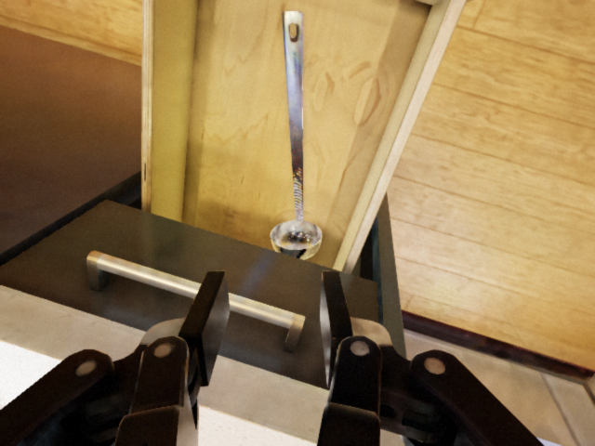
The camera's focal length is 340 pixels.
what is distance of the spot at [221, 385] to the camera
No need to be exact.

21 cm

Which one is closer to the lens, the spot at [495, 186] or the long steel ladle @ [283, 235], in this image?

the long steel ladle @ [283, 235]

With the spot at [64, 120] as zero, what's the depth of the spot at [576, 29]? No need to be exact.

29 cm

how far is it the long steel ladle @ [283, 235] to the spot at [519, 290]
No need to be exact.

105 cm

